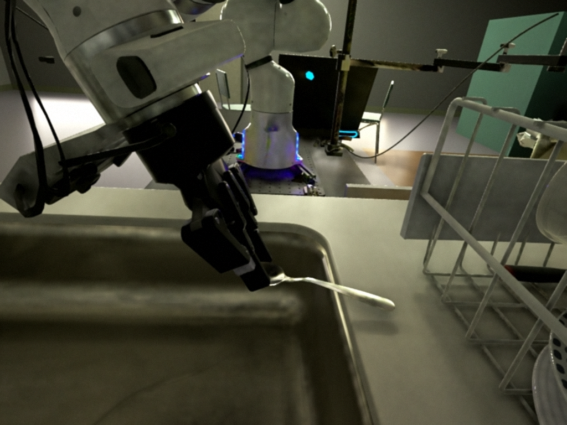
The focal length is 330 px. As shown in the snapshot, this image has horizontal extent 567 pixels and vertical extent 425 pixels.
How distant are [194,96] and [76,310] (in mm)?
398

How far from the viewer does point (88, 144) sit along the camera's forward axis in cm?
23.7

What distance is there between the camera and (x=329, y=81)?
125.2 centimetres

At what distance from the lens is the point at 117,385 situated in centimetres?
37.9

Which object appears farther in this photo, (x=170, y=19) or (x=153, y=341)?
(x=153, y=341)

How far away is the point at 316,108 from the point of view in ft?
4.415

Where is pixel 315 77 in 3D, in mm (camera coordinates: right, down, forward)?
(121, -511, 1238)

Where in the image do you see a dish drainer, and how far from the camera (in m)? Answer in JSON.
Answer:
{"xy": [451, 184], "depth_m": 0.335}

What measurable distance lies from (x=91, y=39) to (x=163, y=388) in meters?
0.360

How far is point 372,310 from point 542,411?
13.5cm

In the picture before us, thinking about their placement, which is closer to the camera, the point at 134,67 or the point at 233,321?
the point at 134,67

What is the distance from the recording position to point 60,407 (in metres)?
0.354

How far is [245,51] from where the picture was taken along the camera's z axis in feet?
2.487

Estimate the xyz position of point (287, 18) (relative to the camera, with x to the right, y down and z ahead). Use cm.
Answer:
(0.8, -42.1, 70.8)

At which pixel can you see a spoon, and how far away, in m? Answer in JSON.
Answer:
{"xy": [276, 278], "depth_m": 0.325}

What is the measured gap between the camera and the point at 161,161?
239 mm

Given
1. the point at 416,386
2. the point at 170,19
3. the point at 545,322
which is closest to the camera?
the point at 545,322

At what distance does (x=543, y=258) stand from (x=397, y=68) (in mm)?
852

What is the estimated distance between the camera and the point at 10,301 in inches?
18.51
